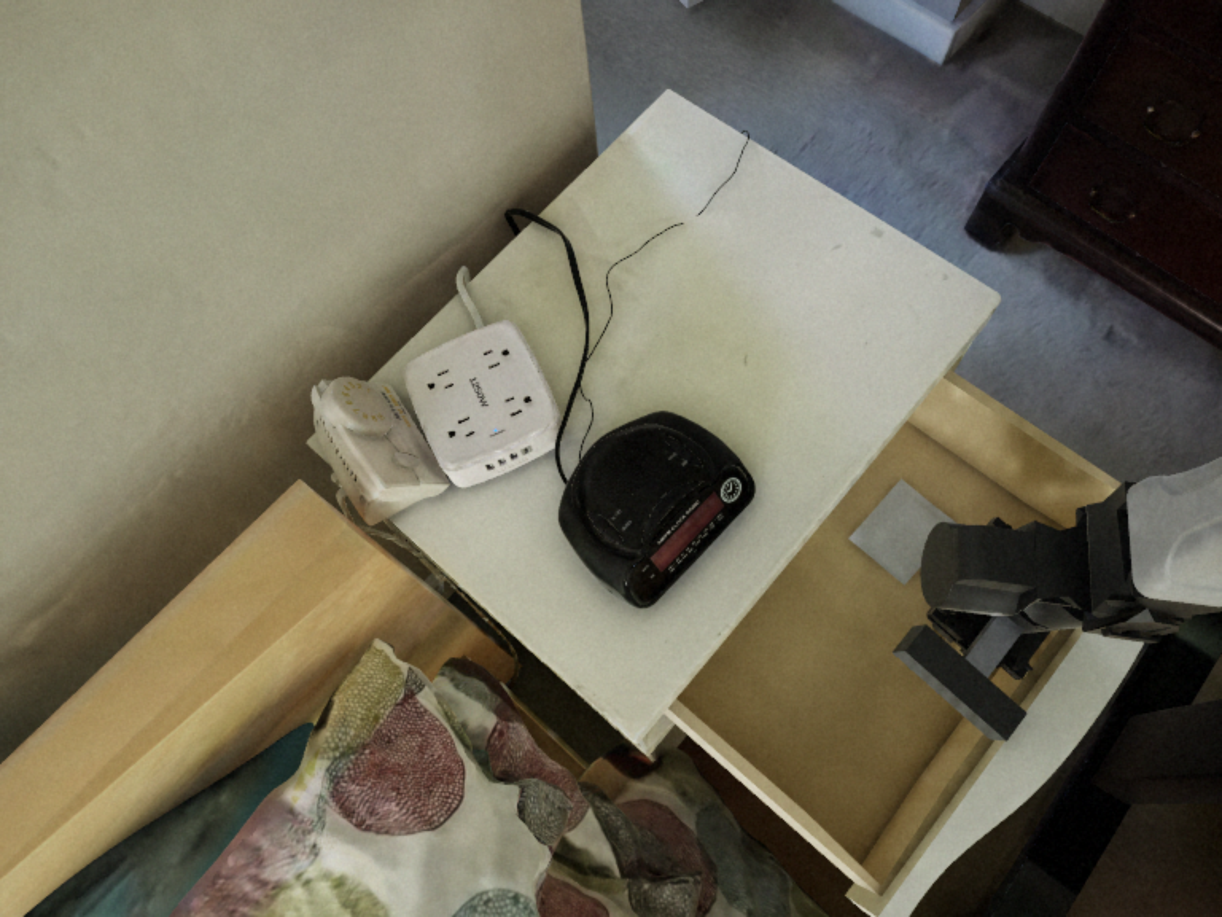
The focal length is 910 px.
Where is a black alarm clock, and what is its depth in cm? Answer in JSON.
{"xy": [657, 478], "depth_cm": 65.3}
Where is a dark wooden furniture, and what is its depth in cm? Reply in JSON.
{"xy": [1078, 163], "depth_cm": 129.9}
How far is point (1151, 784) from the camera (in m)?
0.974
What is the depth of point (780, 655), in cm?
83.1
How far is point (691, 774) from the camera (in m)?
1.074
